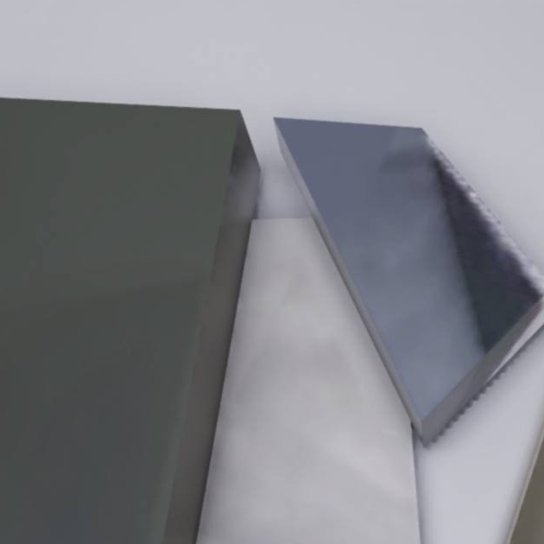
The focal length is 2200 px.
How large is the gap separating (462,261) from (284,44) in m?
0.13

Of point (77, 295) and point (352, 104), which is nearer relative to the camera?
point (77, 295)

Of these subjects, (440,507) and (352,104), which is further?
(352,104)

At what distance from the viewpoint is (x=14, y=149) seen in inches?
30.77

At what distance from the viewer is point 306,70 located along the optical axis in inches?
33.18

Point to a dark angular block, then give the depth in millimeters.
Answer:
(423, 266), 768 millimeters

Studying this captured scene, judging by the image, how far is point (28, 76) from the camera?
854 millimetres

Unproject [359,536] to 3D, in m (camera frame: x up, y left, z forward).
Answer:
(-0.092, -0.030, 0.764)

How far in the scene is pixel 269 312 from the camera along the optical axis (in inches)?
31.46

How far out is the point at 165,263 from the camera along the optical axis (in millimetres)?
756

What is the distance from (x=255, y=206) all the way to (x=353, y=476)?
114 millimetres

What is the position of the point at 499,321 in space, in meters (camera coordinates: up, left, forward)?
(-0.017, -0.078, 0.757)

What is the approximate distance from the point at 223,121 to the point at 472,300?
0.11 m

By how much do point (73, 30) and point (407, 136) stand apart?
0.15m

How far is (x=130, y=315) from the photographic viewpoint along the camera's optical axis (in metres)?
0.75

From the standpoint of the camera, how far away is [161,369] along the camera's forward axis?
0.74 meters

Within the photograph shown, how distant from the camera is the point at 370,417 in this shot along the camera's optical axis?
30.71 inches

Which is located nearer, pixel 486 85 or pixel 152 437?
pixel 152 437
